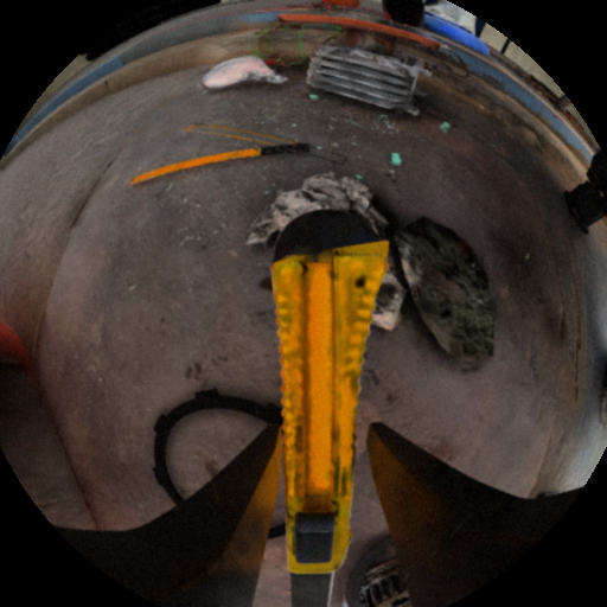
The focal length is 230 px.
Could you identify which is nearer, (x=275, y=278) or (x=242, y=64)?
(x=275, y=278)

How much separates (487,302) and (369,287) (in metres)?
0.12

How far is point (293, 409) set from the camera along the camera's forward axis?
65 millimetres

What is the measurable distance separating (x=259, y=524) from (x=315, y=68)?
33.5cm

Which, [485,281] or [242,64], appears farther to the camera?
[242,64]

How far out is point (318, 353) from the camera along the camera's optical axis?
7.0cm

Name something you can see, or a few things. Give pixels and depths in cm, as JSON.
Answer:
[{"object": "black clutch plate", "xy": [204, 402], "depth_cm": 12.1}, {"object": "yellow utility knife", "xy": [318, 312], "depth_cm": 7.3}, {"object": "finned metal block", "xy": [374, 62], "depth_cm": 13.6}, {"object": "small white bag", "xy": [237, 71], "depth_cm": 18.4}]

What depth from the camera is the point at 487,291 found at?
128mm

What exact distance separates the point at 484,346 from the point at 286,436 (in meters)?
0.14

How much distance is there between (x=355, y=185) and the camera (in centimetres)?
14.2

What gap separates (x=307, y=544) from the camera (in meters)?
0.05

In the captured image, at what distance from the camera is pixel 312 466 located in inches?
2.43

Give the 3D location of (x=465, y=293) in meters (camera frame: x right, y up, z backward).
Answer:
(0.107, 0.007, -0.127)

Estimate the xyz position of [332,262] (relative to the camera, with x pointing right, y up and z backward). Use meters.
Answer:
(0.010, 0.014, -0.076)

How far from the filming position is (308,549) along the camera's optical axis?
0.05 m

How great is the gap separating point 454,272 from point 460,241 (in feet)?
0.09

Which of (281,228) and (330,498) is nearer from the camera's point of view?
(330,498)

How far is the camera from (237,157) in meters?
0.16
